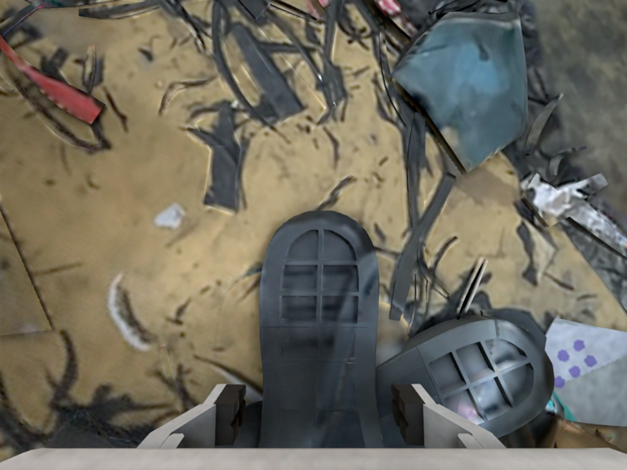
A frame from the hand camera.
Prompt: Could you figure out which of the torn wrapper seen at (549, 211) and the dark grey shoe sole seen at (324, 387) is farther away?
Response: The torn wrapper.

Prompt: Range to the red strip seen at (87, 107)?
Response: Approximately 134 millimeters.

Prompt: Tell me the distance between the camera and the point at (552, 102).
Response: Approximately 151 millimeters.

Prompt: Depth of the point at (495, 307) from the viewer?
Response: Approximately 152 millimeters.

